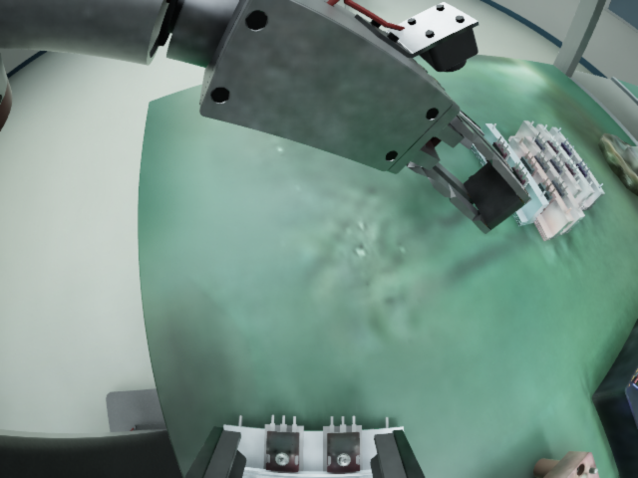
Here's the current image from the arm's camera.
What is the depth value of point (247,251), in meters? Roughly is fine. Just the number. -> 0.19
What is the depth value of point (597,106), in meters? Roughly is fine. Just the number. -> 0.35
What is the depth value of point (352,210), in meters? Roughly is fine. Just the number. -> 0.20
